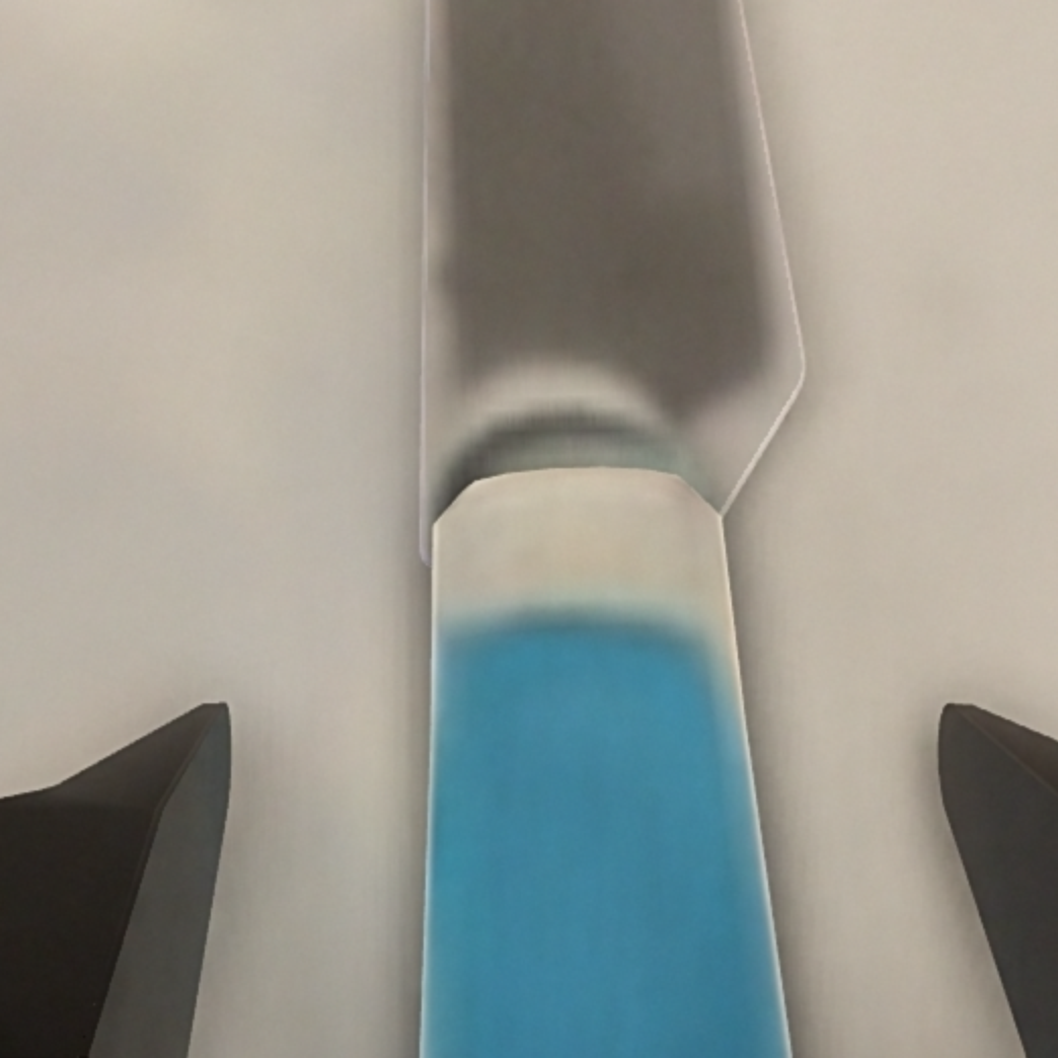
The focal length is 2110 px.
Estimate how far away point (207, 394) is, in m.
0.18
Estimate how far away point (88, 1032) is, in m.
0.10
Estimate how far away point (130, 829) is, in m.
0.12
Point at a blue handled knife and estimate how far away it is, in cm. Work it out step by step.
Pixel: (665, 270)
Endpoints: (422, 355), (804, 359)
Size in pixels = √((804 - 422)² + (359 - 355)²) = 382 px
Actual size ≈ 3.3 cm
Depth = focal length × actual size / size in pixels = 2110 × 3.3 / 382 = 18.2 cm
